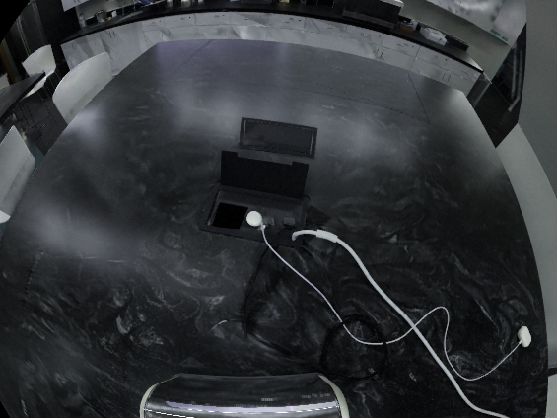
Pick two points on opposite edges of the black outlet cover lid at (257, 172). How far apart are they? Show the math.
Physical size ≈ 19.6 cm
Endpoints: (220, 166), (305, 181)
Size in pixels = sqrt((305 - 220)^2 + (181 - 166)^2) = 86 px
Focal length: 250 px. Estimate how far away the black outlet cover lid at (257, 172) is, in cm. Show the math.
Distance from the camera = focal length * physical size / size in pixels = 250 * 19.6 / 86 = 57.0 cm
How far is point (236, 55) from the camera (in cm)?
89.3
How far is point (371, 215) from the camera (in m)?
0.57
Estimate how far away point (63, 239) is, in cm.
40.8
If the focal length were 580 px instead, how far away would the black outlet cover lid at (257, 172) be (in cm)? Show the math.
Distance from the camera = focal length * physical size / size in pixels = 580 * 19.6 / 86 = 132.2 cm
